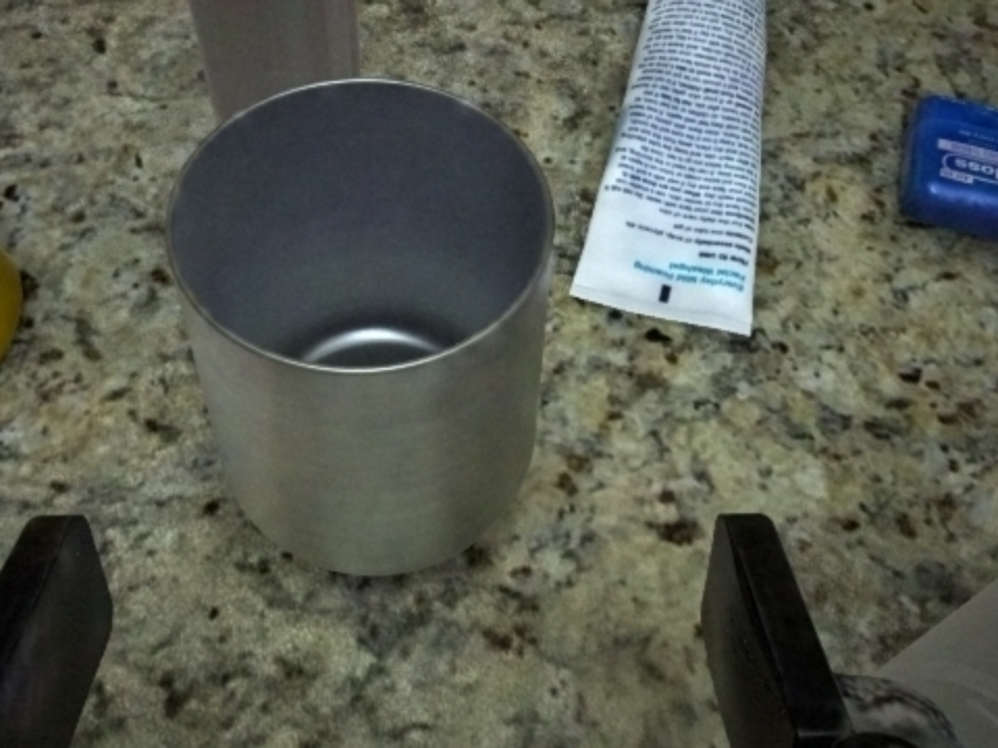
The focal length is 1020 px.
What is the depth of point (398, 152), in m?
0.247
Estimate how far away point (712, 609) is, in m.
0.140
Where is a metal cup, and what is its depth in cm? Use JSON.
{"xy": [412, 281], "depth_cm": 29.2}
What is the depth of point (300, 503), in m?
0.234
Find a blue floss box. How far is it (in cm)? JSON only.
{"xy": [969, 144], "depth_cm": 35.3}
